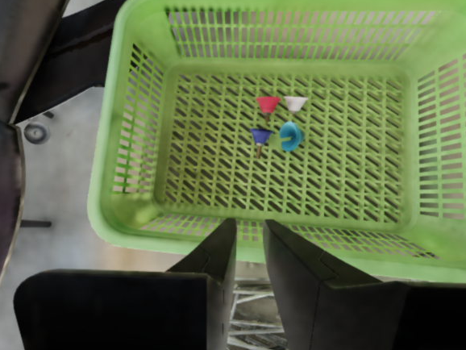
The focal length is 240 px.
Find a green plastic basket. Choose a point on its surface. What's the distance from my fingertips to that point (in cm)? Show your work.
Where the fingertips would meet: at (249, 230), depth ≈ 10.8 cm
Green plastic basket: at (124, 225), depth ≈ 17.1 cm
Forward = object depth - fingertip depth = 17.1 - 10.8 = 6.3 cm
Right of the fingertips ≈ -8.1 cm
Down from the fingertips ≈ 1.2 cm
Total distance = sqrt(forward^2 + right^2 + down^2) = sqrt(6.3^2 + (-8.1)^2 + 1.2^2) = 10.3 cm
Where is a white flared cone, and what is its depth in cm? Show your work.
Location: (292, 102)
Opposite edges: (285, 95), (301, 107)
Size in pixels = sqrt((301 - 285)^2 + (107 - 95)^2) = 20 px
Physical size ≈ 1.9 cm
Depth = focal length * physical size / size in pixels = 240 * 1.9 / 20 = 22.8 cm
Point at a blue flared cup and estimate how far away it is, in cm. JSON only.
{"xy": [297, 139], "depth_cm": 20.1}
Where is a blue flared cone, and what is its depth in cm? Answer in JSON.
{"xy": [263, 135], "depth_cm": 21.2}
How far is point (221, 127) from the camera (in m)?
0.23
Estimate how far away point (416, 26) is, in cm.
18.2
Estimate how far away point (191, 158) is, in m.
0.24
